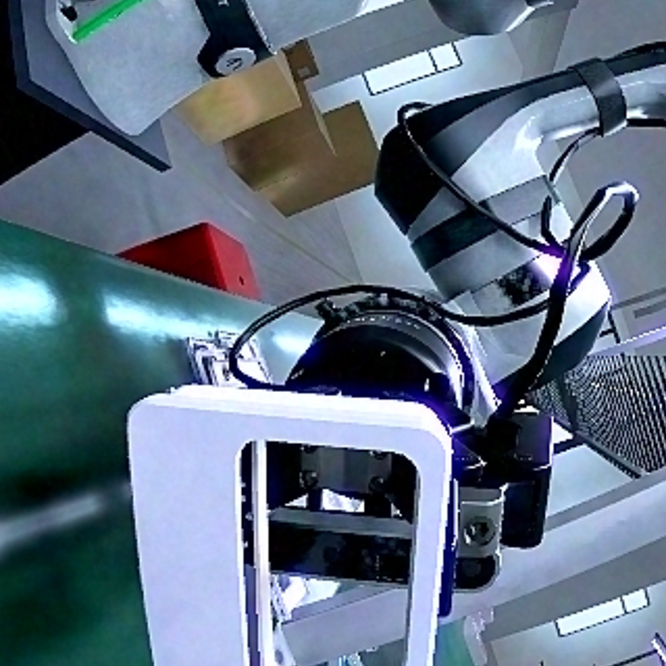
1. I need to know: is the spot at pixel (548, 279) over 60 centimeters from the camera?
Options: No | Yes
No
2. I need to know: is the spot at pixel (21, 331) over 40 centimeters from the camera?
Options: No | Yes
No
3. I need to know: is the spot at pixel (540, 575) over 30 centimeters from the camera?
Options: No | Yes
Yes
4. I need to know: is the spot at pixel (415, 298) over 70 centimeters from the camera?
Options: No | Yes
No
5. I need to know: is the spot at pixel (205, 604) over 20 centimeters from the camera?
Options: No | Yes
No
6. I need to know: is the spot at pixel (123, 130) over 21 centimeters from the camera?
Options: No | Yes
Yes
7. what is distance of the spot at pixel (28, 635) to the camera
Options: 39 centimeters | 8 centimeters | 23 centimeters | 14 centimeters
23 centimeters
